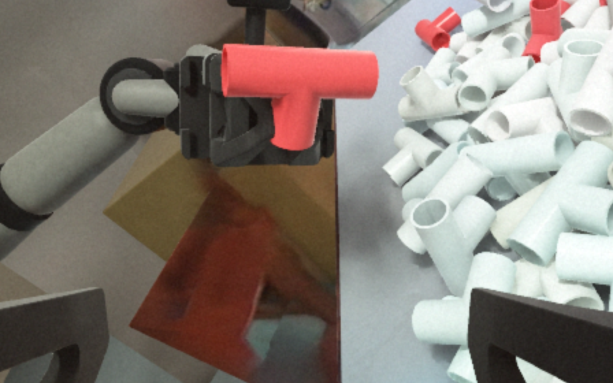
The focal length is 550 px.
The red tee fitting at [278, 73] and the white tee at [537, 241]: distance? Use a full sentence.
Between the red tee fitting at [278, 73] and the white tee at [537, 241], the distance is 6.3 inches.

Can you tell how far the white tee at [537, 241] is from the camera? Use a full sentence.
The camera sees the white tee at [537, 241] at a depth of 11.3 inches.

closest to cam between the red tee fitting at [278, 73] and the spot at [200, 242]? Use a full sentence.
Of the red tee fitting at [278, 73] and the spot at [200, 242], the camera is closer to the red tee fitting at [278, 73].

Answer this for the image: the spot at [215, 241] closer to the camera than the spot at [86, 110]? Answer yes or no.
No

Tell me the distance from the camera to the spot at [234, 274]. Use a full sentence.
Looking through the camera, the spot at [234, 274] is about 42.9 inches away.

